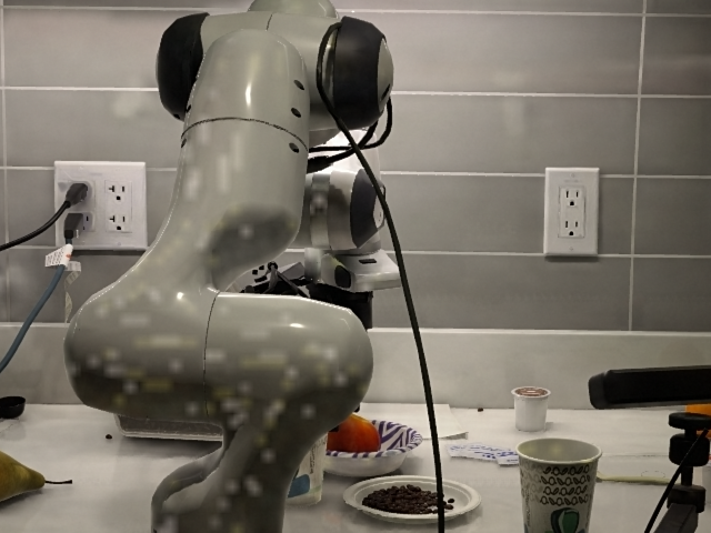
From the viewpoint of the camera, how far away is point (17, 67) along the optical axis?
263.1cm

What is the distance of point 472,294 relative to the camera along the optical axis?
2690 mm

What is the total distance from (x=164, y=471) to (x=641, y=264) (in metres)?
0.69

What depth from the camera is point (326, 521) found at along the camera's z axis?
2254mm

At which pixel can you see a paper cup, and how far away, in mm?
(548,486), 2097 mm

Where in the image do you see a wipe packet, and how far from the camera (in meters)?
[479, 452], 2.497 meters

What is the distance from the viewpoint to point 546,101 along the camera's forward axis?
8.657 ft

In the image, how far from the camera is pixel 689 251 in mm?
2679

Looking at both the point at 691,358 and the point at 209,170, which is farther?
the point at 691,358

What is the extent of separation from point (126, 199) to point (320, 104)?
825 mm

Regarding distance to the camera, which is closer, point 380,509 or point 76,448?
point 380,509

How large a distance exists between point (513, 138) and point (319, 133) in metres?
0.63

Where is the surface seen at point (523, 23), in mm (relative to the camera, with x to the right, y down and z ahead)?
(212, -305, 2619)

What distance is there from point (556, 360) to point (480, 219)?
0.21m

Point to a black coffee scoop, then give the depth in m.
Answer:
(3, 410), 2.608 m

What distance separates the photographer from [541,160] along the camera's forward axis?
2.65 metres

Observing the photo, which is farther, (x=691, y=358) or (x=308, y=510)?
(x=691, y=358)

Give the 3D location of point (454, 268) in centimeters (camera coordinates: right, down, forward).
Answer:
(12.8, 0.2, 268.2)

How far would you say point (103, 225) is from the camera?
8.738 feet

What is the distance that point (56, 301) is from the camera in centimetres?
269.2

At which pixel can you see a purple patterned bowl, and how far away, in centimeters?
(372, 462), 239.1 centimeters
